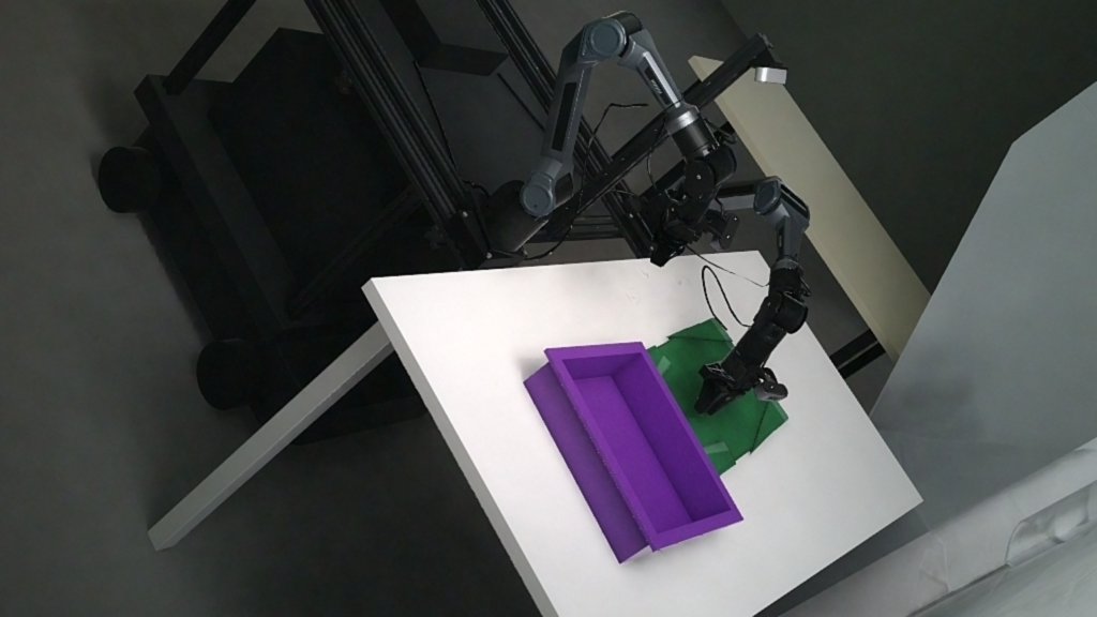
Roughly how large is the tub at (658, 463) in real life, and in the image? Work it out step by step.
True span ~ 34.9 cm
Opposite edges: (577, 346), (682, 542)
Apparent span = sqrt((682 - 577)**2 + (542 - 346)**2) = 222 px
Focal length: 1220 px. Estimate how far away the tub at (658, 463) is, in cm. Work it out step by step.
Distance from the camera = focal length * true span / apparent span = 1220 * 34.9 / 222 = 191.8 cm
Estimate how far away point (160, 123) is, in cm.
253.1
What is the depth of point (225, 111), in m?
2.565
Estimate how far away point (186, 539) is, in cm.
224.9
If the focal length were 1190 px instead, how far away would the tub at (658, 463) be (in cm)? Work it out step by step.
Distance from the camera = focal length * true span / apparent span = 1190 * 34.9 / 222 = 187.1 cm
